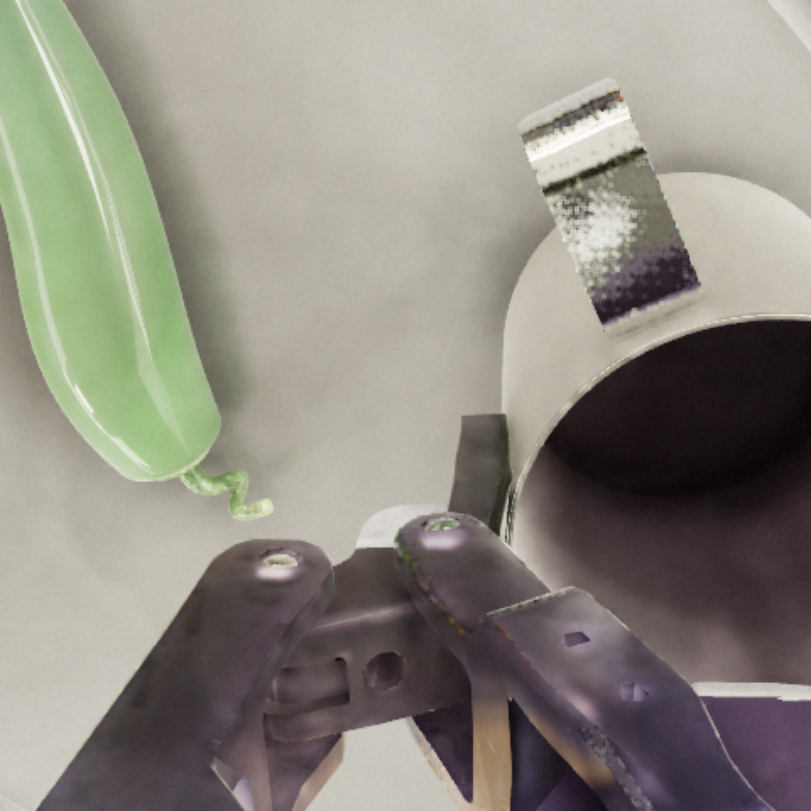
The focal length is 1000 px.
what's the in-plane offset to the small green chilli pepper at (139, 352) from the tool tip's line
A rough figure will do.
11 centimeters left and 1 centimeter up to line up with the small green chilli pepper.
